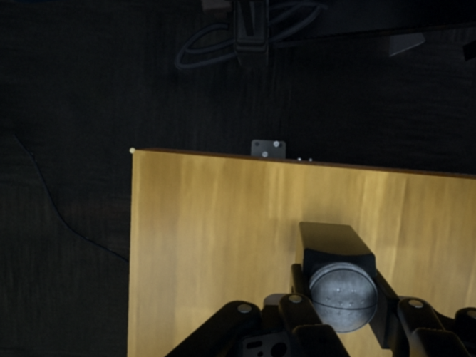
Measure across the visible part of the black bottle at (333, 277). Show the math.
Actual size ≈ 2.9 cm
Edge pixels: (307, 277), (373, 277)
Apparent size = 373 − 307 = 66 px
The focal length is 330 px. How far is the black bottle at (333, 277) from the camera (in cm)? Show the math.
Distance = focal length × actual size / apparent size = 330 × 2.9 / 66 = 14.5 cm
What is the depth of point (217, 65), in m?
0.896
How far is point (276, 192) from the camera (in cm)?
21.3
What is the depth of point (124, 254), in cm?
96.8
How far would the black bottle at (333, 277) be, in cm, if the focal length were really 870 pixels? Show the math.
Distance = focal length × actual size / apparent size = 870 × 2.9 / 66 = 38.2 cm
